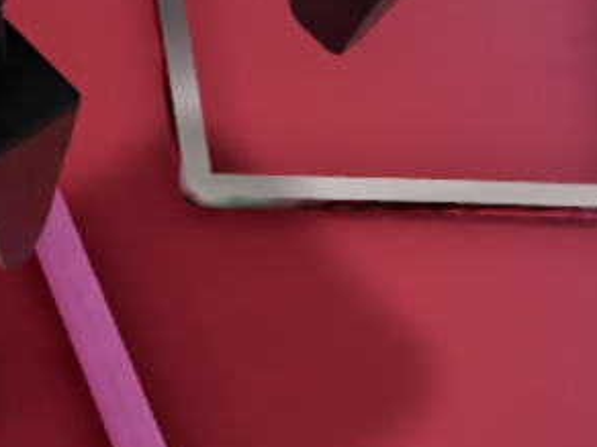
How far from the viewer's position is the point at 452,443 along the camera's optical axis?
0.53 metres

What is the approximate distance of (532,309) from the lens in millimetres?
546

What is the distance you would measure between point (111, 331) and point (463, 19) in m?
0.09

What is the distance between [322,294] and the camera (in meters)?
0.55

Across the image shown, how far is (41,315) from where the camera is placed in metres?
0.54

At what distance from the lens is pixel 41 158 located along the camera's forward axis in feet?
1.44

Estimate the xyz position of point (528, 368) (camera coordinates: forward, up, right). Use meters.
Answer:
(0.540, -0.022, 0.035)

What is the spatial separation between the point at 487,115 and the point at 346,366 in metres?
0.05

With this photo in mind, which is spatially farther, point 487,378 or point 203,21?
point 203,21

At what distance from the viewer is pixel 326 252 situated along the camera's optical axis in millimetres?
551

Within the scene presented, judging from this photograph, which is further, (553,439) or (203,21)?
(203,21)

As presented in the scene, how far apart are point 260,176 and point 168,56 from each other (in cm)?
2.8

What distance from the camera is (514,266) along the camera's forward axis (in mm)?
550

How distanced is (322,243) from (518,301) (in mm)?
32

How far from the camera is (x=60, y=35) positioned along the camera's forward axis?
1.881 ft

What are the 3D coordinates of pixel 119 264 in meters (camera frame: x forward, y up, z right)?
(0.548, -0.006, -0.028)
